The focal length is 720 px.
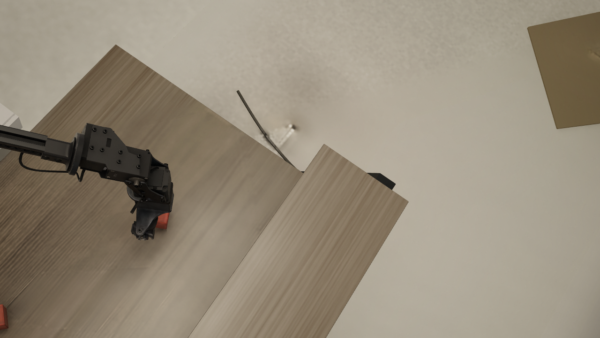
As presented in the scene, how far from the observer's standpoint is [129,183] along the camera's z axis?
863 mm

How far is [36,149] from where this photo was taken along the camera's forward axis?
0.816 m

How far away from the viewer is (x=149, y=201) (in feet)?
3.063

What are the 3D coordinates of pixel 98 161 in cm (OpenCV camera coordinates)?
(-23.3, -0.8, 83.6)

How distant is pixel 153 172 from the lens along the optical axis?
0.901 meters

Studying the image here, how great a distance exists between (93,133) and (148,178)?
0.269 feet

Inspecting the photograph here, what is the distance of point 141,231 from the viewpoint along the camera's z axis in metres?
0.950

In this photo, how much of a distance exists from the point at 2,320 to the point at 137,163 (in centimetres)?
32.4

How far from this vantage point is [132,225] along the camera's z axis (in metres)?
0.970

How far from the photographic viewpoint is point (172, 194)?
96.7cm

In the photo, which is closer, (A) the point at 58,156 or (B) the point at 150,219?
(A) the point at 58,156

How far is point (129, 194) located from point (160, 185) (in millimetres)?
54

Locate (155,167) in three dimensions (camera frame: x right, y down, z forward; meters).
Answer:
(-0.180, -0.002, 0.899)

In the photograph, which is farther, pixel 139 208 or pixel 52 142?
pixel 139 208

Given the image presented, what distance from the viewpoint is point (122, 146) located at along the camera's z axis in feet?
2.809

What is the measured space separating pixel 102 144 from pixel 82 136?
0.025m

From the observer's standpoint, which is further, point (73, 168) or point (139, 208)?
point (139, 208)

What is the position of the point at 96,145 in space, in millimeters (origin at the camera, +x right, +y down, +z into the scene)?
(-237, -28, 842)

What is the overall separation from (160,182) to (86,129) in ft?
0.369

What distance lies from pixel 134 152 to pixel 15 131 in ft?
0.441

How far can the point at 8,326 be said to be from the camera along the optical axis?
1004 mm
